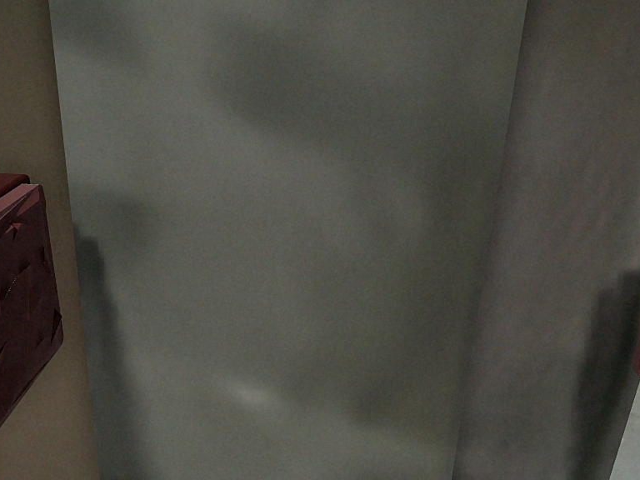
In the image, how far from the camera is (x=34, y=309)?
70 mm

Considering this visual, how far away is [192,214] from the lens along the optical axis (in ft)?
0.278

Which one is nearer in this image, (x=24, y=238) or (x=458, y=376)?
(x=24, y=238)

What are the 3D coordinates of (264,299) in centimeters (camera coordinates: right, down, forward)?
(-0.8, 0.8, 8.9)

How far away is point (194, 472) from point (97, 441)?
0.63 inches

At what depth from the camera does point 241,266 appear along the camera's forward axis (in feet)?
0.287

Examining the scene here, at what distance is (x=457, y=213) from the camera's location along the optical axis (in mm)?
84

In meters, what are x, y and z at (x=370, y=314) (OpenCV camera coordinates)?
(0.007, 0.011, 0.090)

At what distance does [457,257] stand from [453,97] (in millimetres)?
22

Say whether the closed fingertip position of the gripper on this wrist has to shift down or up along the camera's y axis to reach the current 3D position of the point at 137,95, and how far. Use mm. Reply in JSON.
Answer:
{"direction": "up", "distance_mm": 22}

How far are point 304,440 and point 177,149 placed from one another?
49 millimetres

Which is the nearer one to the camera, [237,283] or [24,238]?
[24,238]

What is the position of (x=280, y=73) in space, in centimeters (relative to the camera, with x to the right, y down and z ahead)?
(-0.5, -2.0, 7.8)

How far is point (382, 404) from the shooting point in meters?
0.096

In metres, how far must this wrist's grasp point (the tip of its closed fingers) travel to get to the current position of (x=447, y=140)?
0.021

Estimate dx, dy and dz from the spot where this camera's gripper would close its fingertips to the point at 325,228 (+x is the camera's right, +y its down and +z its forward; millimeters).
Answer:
(-3, -6, 9)

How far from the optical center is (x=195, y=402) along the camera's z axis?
0.096 m

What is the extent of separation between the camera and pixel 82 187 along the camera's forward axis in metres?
0.084

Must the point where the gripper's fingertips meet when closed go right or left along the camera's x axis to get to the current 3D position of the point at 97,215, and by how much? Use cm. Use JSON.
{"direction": "left", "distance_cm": 3.4}

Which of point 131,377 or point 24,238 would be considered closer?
point 24,238

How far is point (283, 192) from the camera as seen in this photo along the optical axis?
83 mm

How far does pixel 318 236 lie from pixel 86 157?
3.2cm

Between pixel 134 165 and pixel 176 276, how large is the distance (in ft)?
0.054

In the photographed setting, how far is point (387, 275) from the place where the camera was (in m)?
0.088
